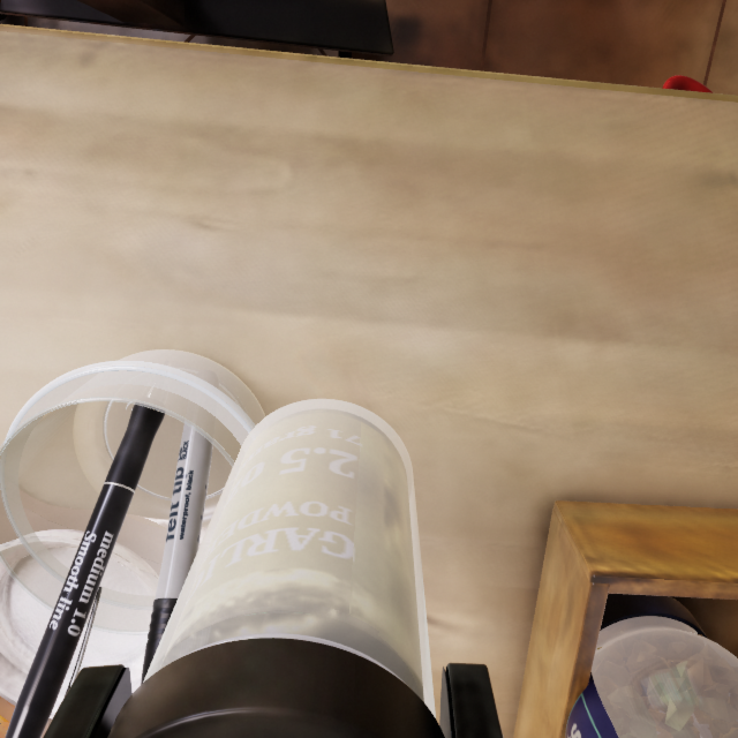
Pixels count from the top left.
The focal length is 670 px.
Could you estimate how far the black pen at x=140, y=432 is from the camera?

244mm.

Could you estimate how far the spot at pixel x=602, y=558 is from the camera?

248mm.

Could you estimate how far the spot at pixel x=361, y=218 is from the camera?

250mm.

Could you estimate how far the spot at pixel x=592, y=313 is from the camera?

261mm.

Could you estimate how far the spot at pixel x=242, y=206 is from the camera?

249mm.

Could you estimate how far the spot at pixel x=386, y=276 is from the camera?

257mm.

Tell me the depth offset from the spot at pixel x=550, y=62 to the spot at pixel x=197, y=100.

-818mm.

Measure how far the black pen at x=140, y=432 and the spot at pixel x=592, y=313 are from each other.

177mm.

